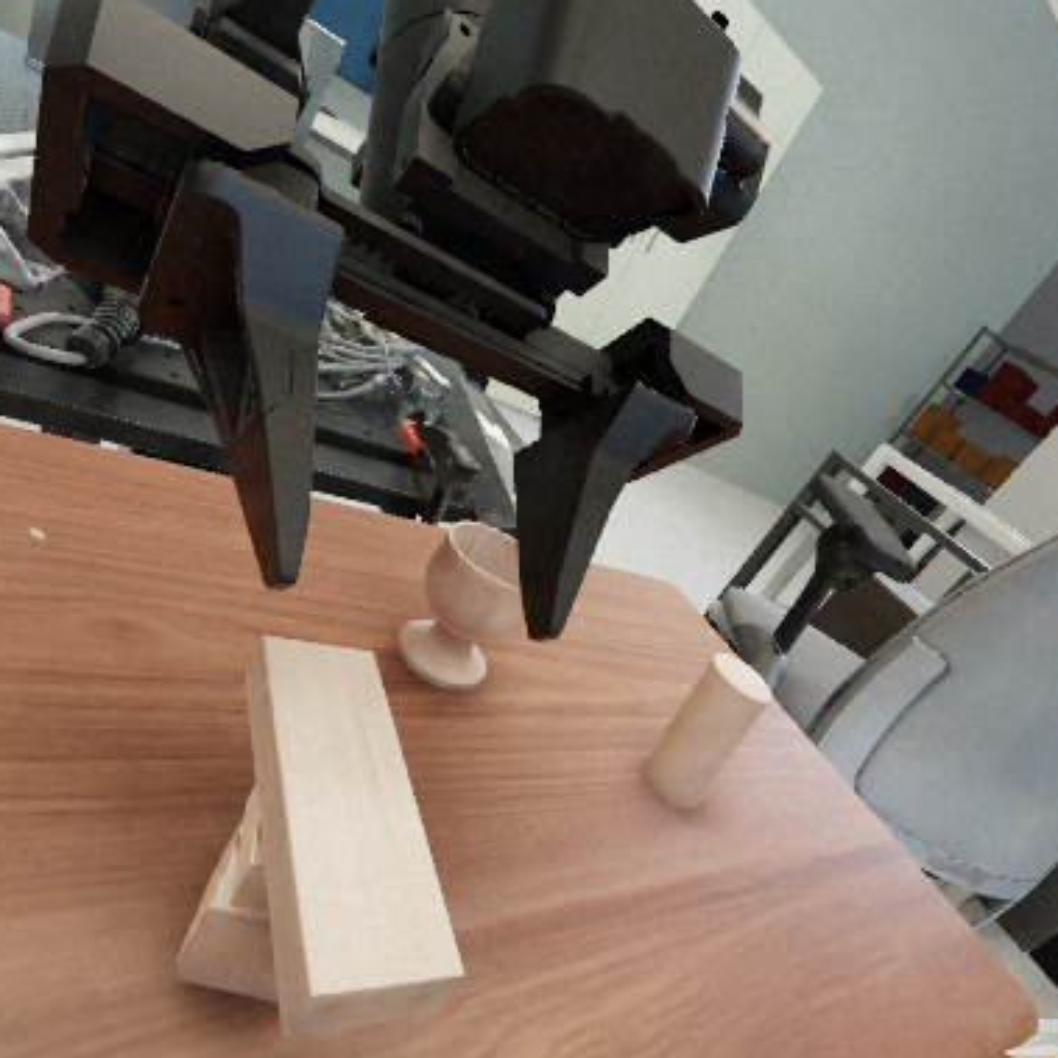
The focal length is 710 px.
Tell me the distance from the viewpoint to the wooden cup at <478, 584>. No need to be exact.
around 27 cm
which is nearer, the wooden rectangular block at <328, 944> or the wooden cylinder
the wooden rectangular block
Is the wooden rectangular block at <328, 944>'s width under 5 cm? Yes or no?
yes
